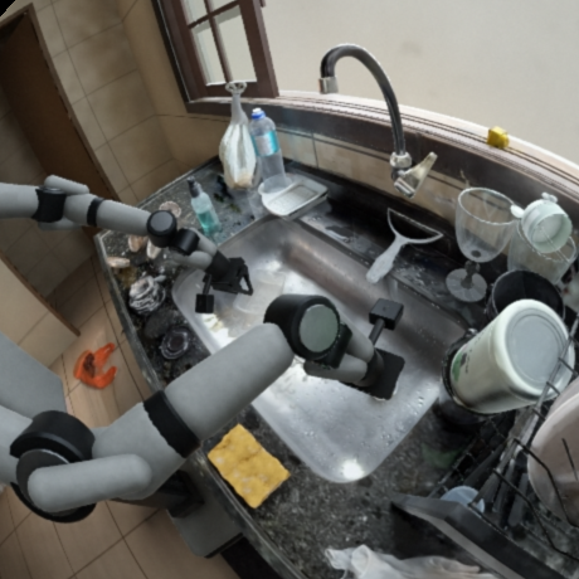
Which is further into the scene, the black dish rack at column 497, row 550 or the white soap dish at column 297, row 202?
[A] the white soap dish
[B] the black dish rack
A

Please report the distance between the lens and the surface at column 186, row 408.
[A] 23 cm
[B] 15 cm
A

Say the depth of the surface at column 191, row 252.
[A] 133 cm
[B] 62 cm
B

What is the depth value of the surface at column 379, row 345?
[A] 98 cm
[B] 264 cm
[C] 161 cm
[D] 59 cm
D

